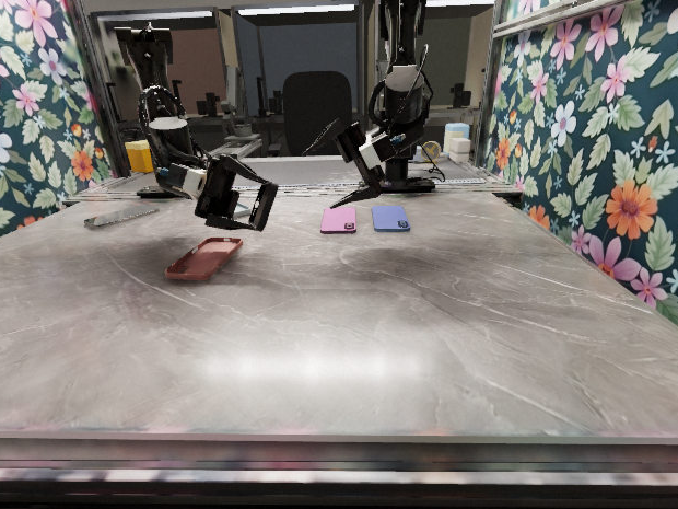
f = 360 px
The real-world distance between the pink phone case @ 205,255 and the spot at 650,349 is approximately 622 millimeters.
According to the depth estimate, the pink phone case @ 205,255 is 623 millimeters from the camera.
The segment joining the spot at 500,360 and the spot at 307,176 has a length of 925 millimeters.
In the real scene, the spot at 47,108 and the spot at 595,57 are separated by 1287 millimeters, point to point.
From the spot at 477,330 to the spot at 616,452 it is 158 millimeters.
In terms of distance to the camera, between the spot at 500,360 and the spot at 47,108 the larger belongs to the spot at 47,108.
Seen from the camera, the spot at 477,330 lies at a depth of 418 millimeters.
